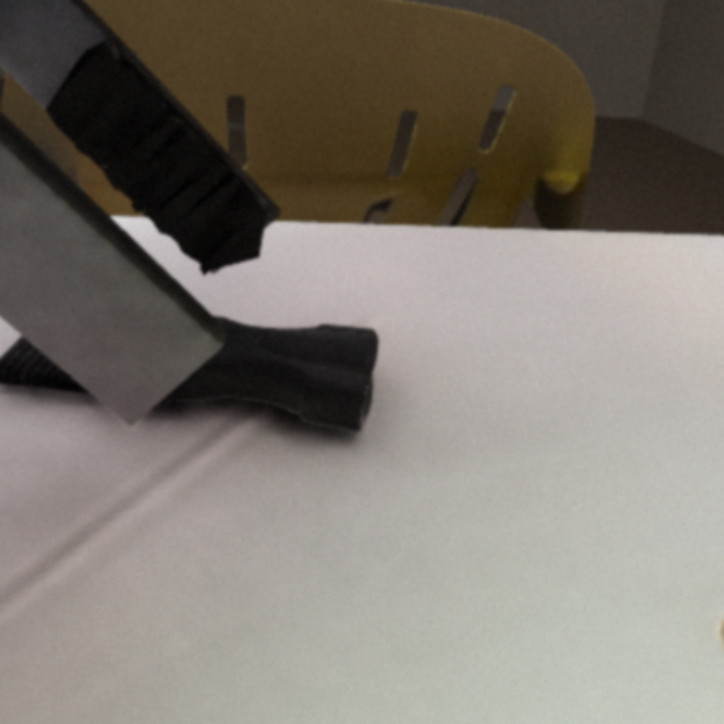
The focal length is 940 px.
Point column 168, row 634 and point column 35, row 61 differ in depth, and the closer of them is point column 168, row 634.
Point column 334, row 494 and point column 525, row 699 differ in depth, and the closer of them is point column 525, row 699.
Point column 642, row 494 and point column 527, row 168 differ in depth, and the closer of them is point column 642, row 494.
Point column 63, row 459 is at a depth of 15.0 centimeters.
